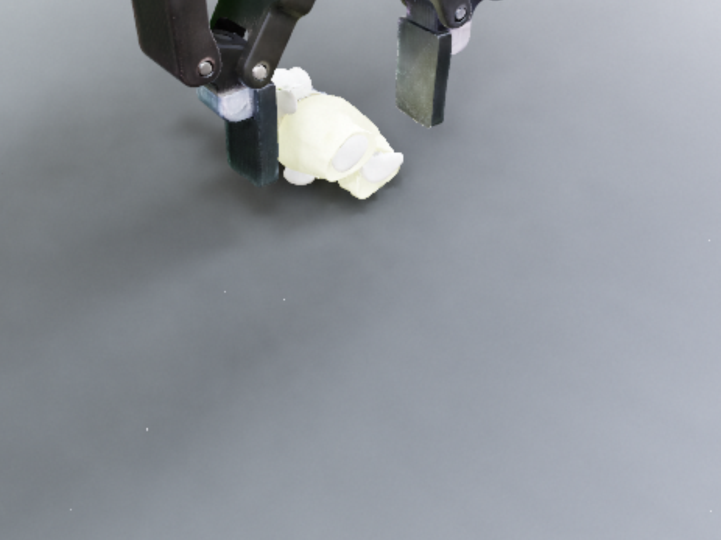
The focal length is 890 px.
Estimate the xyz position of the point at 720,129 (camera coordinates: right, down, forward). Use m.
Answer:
(0.152, -0.059, 0.383)

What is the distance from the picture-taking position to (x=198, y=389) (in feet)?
0.835

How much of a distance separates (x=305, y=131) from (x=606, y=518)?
0.527 feet

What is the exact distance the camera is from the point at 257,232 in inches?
12.34

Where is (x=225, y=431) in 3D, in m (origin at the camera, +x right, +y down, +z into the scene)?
(-0.037, 0.044, 0.243)

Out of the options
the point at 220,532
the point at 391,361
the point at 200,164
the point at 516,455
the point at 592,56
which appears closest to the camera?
the point at 220,532

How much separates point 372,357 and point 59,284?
10.6 cm

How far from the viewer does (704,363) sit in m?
0.272

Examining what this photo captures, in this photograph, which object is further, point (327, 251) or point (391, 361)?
point (327, 251)

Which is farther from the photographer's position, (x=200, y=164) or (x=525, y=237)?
(x=200, y=164)

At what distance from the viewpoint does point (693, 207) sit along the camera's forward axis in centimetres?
33.7

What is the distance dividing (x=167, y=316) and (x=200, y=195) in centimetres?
6.7

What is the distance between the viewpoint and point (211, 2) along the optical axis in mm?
468

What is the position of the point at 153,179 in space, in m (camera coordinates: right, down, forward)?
(-0.079, -0.034, 0.337)

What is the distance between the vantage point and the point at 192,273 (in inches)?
11.60

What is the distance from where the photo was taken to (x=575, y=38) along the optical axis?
17.70 inches

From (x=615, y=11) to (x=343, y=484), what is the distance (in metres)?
0.342

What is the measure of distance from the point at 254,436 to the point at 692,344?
0.452 ft

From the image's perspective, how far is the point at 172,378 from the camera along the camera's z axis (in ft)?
0.844

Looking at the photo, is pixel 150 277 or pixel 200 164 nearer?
pixel 150 277

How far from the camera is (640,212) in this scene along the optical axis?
0.333m

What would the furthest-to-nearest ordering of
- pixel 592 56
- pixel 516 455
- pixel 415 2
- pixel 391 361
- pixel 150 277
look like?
pixel 592 56 > pixel 415 2 > pixel 150 277 > pixel 391 361 > pixel 516 455

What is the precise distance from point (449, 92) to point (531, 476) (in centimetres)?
21.2
